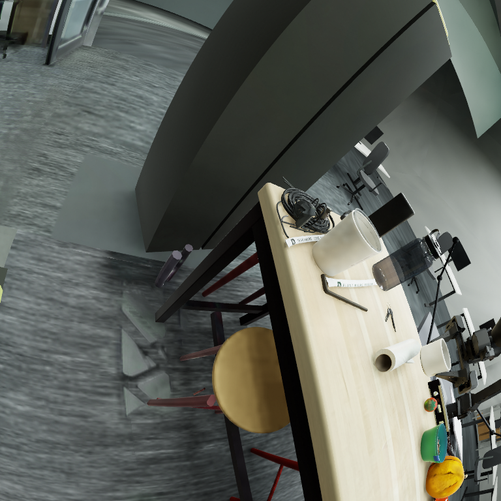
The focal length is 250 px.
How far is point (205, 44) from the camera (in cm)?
81.7
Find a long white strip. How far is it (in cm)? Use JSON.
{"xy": [336, 282], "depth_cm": 49.0}
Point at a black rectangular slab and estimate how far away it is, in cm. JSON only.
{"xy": [402, 212], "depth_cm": 61.5}
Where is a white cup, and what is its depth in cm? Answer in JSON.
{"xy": [432, 358], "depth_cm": 39.0}
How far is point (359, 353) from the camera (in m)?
0.431
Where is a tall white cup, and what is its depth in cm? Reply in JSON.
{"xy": [343, 239], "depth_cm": 43.3}
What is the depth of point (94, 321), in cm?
98.3
